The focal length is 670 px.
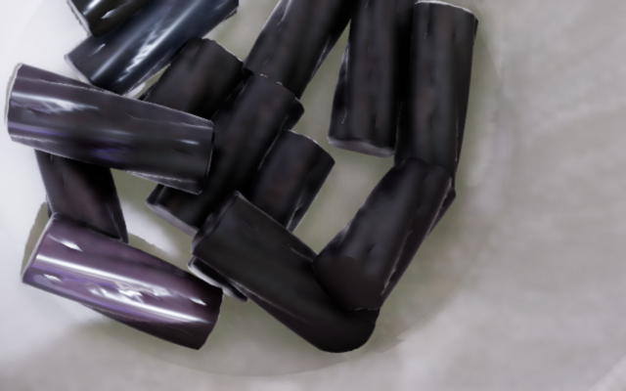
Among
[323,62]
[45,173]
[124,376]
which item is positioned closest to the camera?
[124,376]

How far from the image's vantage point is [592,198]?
12.4 centimetres

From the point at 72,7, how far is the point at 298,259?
8.1 cm

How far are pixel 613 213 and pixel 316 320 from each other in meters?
0.059

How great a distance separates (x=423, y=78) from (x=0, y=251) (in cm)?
9.8

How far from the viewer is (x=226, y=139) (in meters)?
0.152

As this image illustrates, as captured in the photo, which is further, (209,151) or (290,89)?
(290,89)

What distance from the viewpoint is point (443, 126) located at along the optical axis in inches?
6.07

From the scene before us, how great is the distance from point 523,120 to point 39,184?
0.357 feet

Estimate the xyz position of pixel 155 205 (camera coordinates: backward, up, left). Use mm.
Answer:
(-150, -2, 35)

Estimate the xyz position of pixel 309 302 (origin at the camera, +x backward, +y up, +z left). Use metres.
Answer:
(-0.136, -0.022, 0.001)

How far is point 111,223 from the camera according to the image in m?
0.144

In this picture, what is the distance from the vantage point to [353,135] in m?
0.156

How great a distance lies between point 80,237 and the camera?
0.131m

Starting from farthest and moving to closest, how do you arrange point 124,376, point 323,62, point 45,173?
point 323,62, point 45,173, point 124,376

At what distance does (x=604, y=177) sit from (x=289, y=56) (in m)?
0.075

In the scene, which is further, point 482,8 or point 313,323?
point 482,8

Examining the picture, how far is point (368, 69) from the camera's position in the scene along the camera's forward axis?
0.523 ft

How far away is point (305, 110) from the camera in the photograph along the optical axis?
17.0cm

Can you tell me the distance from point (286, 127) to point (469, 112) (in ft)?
0.145

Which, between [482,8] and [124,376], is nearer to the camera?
[124,376]

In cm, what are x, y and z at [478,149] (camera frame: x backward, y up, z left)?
(-15.9, 1.1, -3.9)

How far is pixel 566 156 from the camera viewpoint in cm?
13.6
